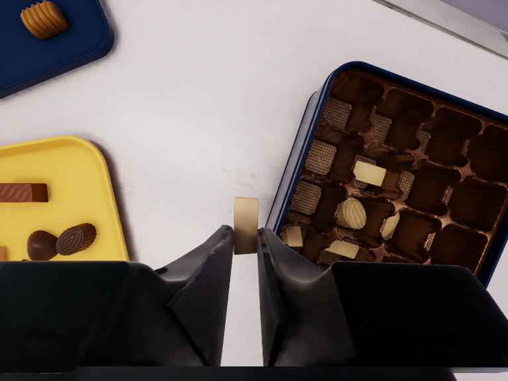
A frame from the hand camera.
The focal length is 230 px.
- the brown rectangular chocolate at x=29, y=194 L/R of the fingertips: left
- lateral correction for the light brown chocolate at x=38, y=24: left
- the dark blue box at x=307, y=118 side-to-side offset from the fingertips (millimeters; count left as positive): -53
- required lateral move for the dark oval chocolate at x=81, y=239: left
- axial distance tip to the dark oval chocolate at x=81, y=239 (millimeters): 35
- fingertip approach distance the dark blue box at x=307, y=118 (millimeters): 109
